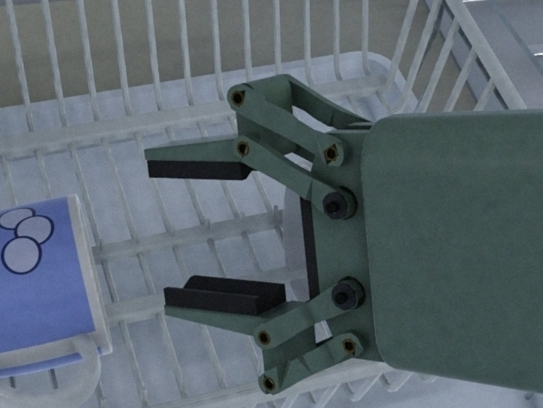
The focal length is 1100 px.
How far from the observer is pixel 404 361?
1.311 ft

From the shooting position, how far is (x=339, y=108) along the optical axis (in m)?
0.429

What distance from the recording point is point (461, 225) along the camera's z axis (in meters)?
0.370

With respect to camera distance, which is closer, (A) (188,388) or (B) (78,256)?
(B) (78,256)

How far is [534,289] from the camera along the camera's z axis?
359mm

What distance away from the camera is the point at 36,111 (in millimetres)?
742

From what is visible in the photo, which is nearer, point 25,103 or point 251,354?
point 251,354

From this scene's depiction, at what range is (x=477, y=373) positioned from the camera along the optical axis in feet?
1.255

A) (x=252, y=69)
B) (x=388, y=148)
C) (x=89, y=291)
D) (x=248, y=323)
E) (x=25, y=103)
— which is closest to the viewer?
(x=388, y=148)

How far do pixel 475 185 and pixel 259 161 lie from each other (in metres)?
0.092

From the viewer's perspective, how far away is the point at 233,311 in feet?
1.484

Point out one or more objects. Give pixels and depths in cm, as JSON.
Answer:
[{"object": "blue mug", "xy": [42, 271], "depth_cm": 52.5}]

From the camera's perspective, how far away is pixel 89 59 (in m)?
0.701

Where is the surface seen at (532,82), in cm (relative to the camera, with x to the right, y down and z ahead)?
(20.8, -9.7, 87.2)

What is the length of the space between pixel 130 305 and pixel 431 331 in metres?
0.261

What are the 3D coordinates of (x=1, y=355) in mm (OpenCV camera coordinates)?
(-131, 73, 532)

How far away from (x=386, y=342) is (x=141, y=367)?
280mm

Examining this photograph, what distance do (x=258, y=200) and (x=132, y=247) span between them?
0.133 m
